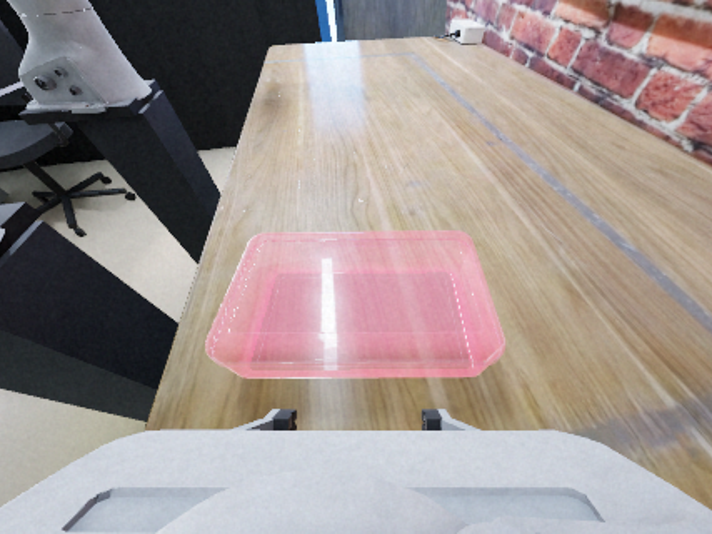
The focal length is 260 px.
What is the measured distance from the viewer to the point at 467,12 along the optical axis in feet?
3.02

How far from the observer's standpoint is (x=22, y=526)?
7.2cm

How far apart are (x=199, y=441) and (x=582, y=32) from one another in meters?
0.91

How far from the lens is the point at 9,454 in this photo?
3.294 feet

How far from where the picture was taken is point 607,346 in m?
0.21

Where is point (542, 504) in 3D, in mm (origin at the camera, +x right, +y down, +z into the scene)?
(55, 69, 71)

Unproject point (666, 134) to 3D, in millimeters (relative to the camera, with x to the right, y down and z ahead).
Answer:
(540, -230, 403)

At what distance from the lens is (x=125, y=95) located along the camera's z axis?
597 millimetres

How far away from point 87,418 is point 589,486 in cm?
152.4

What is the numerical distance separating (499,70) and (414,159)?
53.7 centimetres

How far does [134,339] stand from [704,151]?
0.99 metres

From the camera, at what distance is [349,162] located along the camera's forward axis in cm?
42.2

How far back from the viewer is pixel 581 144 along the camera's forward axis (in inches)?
16.36

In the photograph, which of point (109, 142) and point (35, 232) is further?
point (109, 142)

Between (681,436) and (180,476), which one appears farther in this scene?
(681,436)

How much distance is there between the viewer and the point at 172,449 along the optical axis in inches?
4.14

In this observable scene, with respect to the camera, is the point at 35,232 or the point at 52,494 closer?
the point at 52,494
